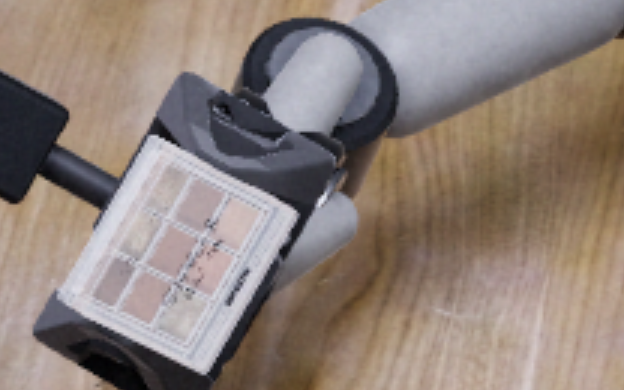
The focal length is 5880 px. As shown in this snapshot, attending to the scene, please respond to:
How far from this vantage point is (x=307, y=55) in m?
2.307

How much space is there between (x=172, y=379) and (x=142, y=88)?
48.7 centimetres

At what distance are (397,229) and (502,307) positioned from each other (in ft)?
0.252

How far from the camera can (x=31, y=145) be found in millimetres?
2203

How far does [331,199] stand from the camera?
2285mm

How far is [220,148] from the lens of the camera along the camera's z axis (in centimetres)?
215.9

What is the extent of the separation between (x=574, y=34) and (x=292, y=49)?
13.0 centimetres

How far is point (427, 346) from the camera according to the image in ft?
7.966

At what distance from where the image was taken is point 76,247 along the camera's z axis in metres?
2.500

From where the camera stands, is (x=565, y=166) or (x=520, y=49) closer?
(x=520, y=49)

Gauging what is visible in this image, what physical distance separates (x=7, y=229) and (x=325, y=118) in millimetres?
262

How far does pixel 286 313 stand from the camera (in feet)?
8.044

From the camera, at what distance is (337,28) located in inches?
92.19

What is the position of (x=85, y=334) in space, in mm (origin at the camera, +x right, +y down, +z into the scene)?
(-82, 51, 2136)

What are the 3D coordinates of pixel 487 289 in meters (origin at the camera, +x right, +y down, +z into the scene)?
(0.074, 0.040, 2.465)

